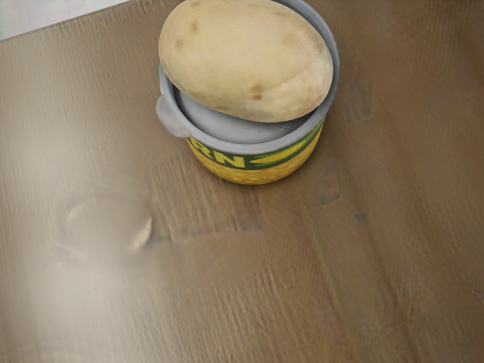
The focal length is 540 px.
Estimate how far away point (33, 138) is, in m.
0.26
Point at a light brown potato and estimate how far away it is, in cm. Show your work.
Location: (221, 40)
Opposite edges: (160, 61), (332, 61)
Size in pixels = 332 − 160 = 172 px
True size ≈ 5.7 cm
Depth = focal length × true size ÷ size in pixels = 540 × 5.7 ÷ 172 = 17.9 cm
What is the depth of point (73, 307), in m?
0.24
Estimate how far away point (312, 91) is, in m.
0.17
